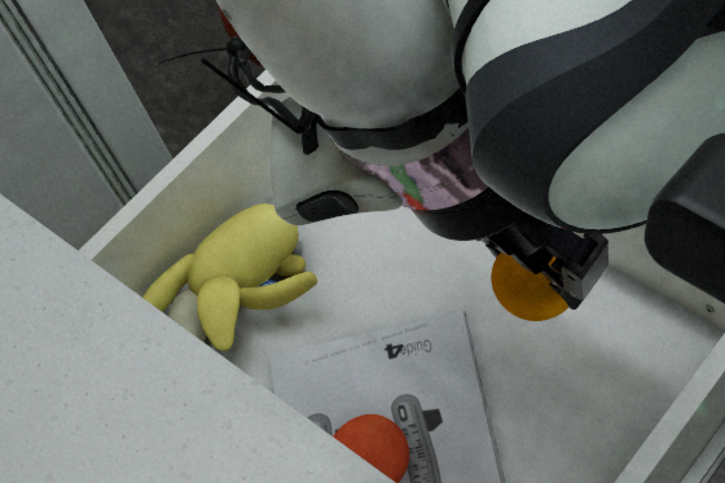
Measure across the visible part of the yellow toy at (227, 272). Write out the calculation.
True span ≈ 6.4 cm
Edges: (203, 239), (255, 309)
Span in the image = sqrt((255 - 203)^2 + (309 - 239)^2) = 87 px
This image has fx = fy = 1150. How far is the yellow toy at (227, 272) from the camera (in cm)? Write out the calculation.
Depth = focal length * true span / span in the image = 1150 * 6.4 / 87 = 84.6 cm
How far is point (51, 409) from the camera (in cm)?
62.5
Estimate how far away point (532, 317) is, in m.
0.697
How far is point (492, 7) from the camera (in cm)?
40.1
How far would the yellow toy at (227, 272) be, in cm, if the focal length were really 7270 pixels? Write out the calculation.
Depth = focal length * true span / span in the image = 7270 * 6.4 / 87 = 534.8 cm
